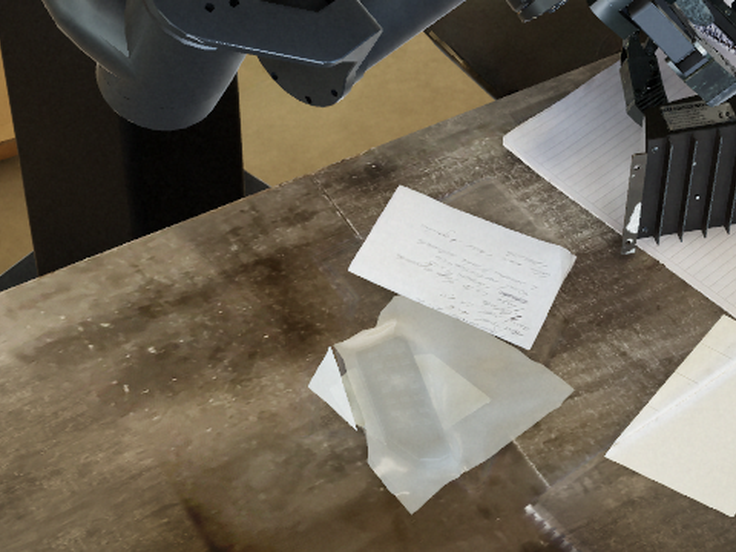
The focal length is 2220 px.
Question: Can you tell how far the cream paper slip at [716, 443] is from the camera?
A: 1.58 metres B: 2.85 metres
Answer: A

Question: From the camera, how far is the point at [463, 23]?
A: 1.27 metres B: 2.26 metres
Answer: B

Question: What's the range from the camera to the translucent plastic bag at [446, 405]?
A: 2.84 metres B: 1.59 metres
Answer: B

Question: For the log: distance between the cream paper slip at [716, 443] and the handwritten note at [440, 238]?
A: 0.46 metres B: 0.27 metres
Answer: B

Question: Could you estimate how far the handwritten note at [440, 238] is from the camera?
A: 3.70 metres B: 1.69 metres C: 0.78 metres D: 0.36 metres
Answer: B

